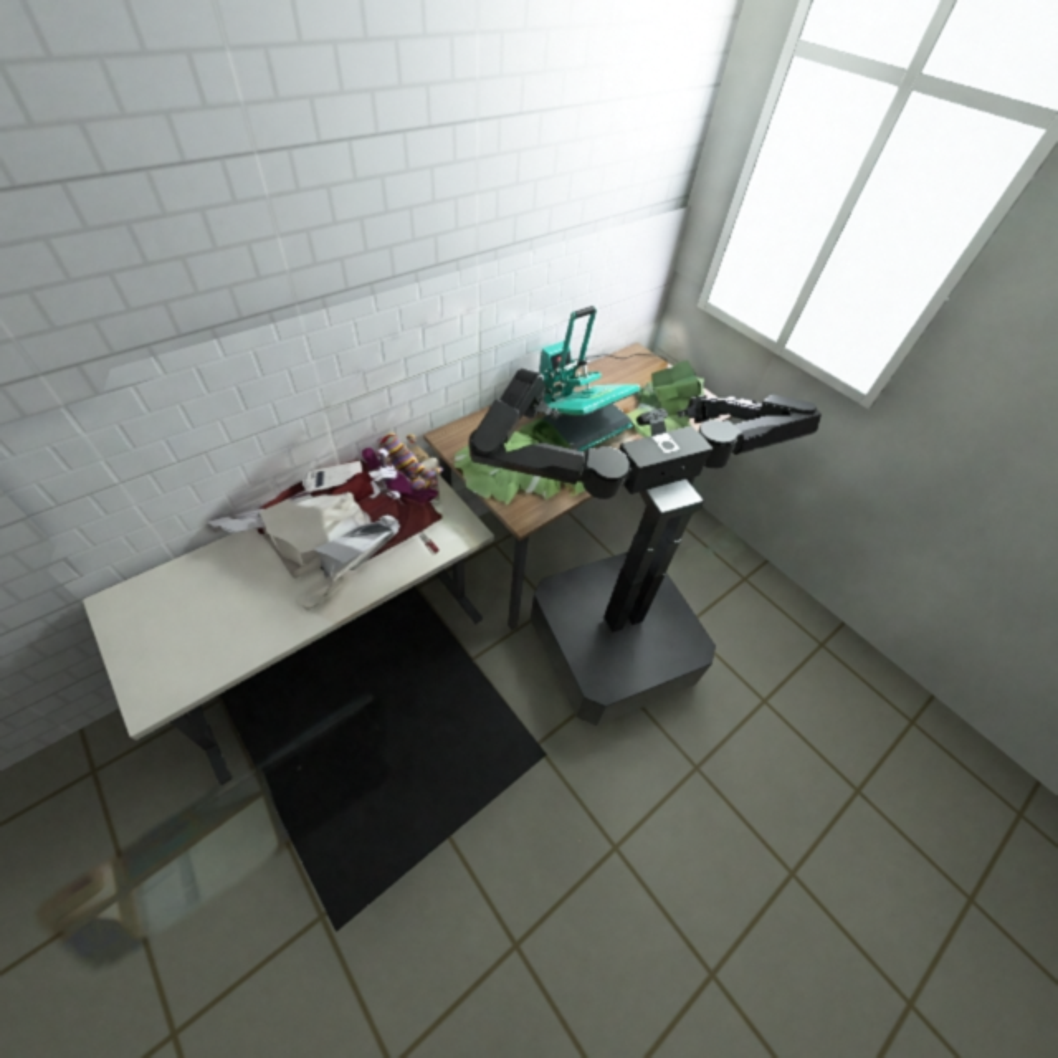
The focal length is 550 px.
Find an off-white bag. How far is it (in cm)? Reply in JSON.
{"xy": [286, 521], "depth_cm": 177.5}
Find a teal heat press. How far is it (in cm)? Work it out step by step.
Location: (582, 428)
Opposite edges: (557, 342), (610, 437)
Size in pixels = √((610 - 557)² + (437 - 342)²) = 109 px
True size ≈ 42.6 cm
Distance from the camera = focal length × true size / size in pixels = 550 × 42.6 / 109 = 215.0 cm
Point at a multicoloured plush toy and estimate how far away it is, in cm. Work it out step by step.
Location: (392, 443)
Opposite edges: (378, 443), (437, 485)
Size in pixels = √((437 - 378)² + (485 - 443)²) = 72 px
True size ≈ 26.4 cm
Distance from the camera = focal length × true size / size in pixels = 550 × 26.4 / 72 = 201.7 cm
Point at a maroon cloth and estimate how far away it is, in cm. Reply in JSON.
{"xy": [420, 514], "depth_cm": 194.9}
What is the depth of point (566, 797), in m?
2.049
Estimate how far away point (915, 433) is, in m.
2.001
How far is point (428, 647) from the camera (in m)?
2.381
